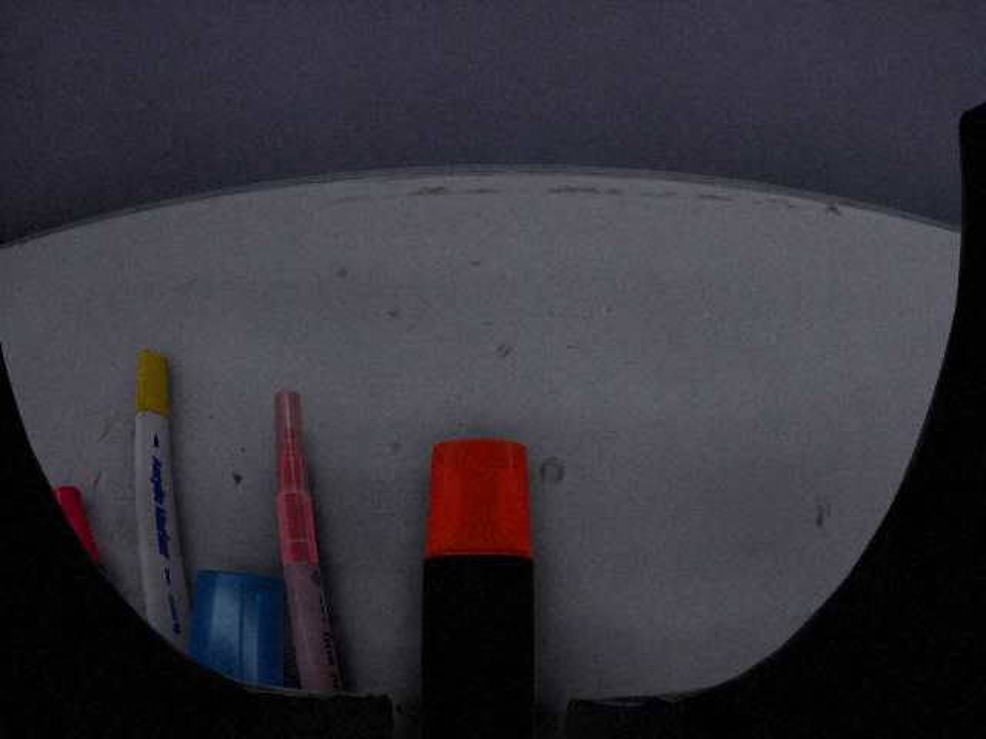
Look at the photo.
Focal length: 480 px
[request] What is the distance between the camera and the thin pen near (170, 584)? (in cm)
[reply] about 10.6 cm
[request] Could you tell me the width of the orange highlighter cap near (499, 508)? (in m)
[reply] about 0.026 m
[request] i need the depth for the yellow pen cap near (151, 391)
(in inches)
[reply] about 5.6 in
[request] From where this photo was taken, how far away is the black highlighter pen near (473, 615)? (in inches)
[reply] about 3.9 in
